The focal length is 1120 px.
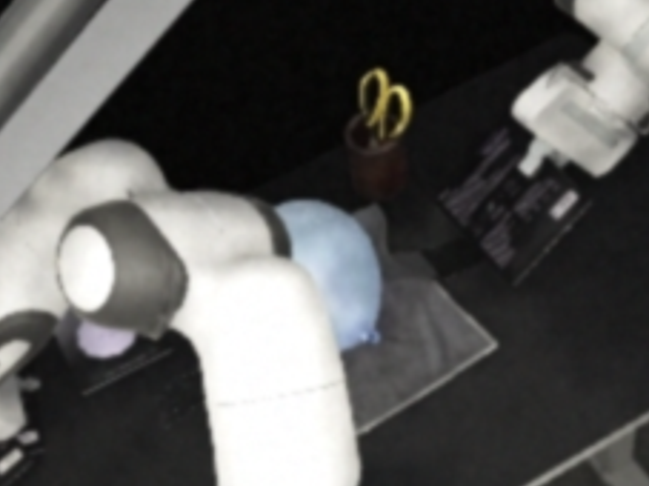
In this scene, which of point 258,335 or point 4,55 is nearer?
point 4,55

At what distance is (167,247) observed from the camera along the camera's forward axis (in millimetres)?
856

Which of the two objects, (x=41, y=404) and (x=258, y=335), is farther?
(x=41, y=404)

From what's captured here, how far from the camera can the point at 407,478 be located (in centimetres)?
133.1

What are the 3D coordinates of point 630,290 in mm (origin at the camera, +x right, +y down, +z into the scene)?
(392, 60, 1454)

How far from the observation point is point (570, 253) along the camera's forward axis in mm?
1505

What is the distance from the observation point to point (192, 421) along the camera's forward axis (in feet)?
4.66

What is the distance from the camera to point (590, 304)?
57.05 inches

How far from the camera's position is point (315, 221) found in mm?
1361

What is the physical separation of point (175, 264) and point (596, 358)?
2.360 ft

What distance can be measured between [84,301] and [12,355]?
0.783 ft

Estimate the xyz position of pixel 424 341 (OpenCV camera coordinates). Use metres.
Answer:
(0.128, 0.126, 1.442)

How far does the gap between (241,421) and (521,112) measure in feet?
1.91

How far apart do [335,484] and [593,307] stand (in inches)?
27.56

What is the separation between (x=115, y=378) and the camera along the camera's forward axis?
147.8 centimetres

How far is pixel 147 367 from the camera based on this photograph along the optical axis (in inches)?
58.38
